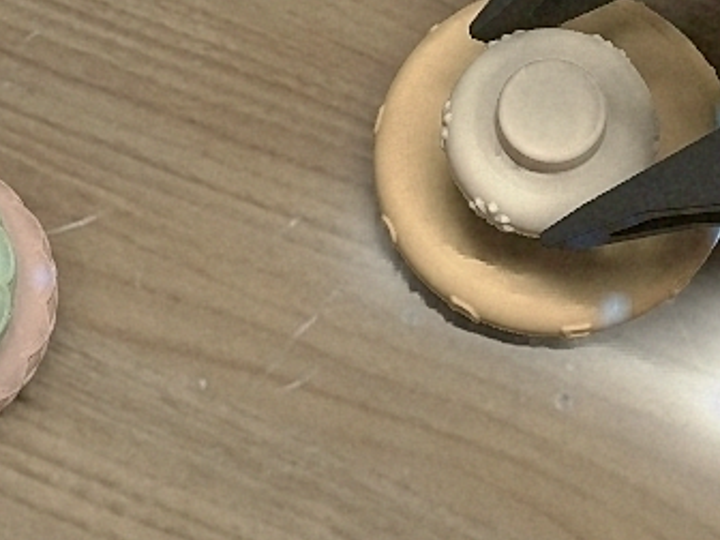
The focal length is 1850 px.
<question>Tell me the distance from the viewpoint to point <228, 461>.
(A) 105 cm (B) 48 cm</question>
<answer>(B)</answer>
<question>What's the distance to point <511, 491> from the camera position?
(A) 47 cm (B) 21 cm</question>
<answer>(A)</answer>
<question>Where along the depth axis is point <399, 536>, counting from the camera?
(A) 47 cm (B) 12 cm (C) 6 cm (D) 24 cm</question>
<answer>(A)</answer>
